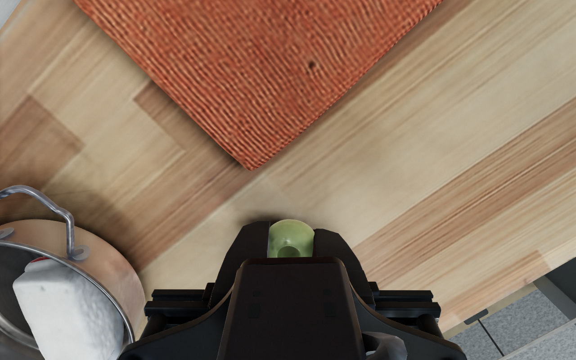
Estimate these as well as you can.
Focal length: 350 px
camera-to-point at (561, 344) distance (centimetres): 100.7
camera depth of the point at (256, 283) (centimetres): 8.2
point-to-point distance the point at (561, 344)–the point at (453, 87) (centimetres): 124.3
